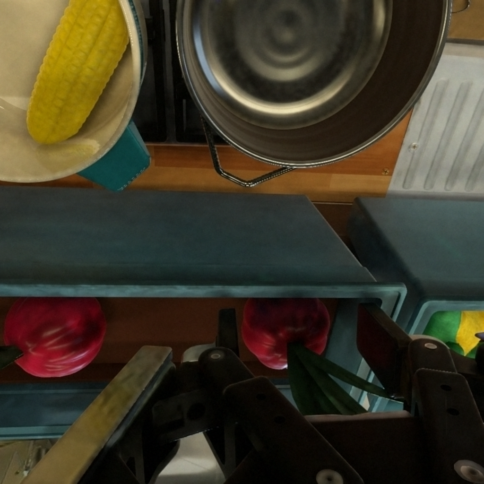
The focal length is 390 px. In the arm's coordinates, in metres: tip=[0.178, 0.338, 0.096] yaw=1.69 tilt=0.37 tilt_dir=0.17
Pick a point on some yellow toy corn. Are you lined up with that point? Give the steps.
Yellow toy corn: pixel (103, 28)
Going straight down, the gripper lands at: (286, 283)
Gap right in the picture ≈ -0.082 m
Gap up in the picture ≈ 0.104 m
Picture right, in the arm's axes = (cos(yaw), sin(yaw)) = (cos(1.69), sin(1.69)) = (-0.119, 0.993)
Picture up, in the arm's axes = (-sin(yaw), cos(yaw)) = (-0.993, -0.119)
Move = gap right · picture right + gap up · picture up = -0.082 · (-0.119, 0.993) + 0.104 · (-0.993, -0.119) = (-0.094, -0.094) m
Target = tip + move = (0.178, 0.338) + (-0.094, -0.094) = (0.084, 0.244) m
Distance to move = √((-0.094)² + (-0.094)²) = 0.133 m
Lined up (within 0.02 m)? 0.133 ≥ 0.02, so no
